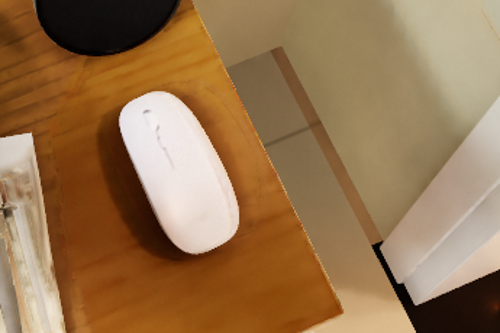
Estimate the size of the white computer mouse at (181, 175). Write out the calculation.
Real span ≈ 11.3 cm
Endpoints: (141, 95), (217, 246)
Span in pixels = √((217 − 141)² + (246 − 95)²) = 169 px
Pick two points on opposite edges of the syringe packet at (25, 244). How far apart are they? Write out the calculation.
Real span ≈ 2.8 cm
Endpoints: (7, 248), (49, 240)
Span in pixels = √((49 − 7)² + (248 − 240)²) = 43 px
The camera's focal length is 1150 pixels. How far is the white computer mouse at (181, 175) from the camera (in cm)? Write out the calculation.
Distance = focal length × real span / span in pixels = 1150 × 11.3 / 169 = 76.9 cm
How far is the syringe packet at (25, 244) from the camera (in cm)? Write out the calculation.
Distance = focal length × real span / span in pixels = 1150 × 2.8 / 43 = 74.9 cm
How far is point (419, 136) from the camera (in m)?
1.409
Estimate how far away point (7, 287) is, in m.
0.738
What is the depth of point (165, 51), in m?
0.802
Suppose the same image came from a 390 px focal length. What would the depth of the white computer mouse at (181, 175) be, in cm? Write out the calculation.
Distance = focal length × real span / span in pixels = 390 × 11.3 / 169 = 26.1 cm
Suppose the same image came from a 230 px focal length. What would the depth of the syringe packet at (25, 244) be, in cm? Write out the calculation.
Distance = focal length × real span / span in pixels = 230 × 2.8 / 43 = 15.0 cm
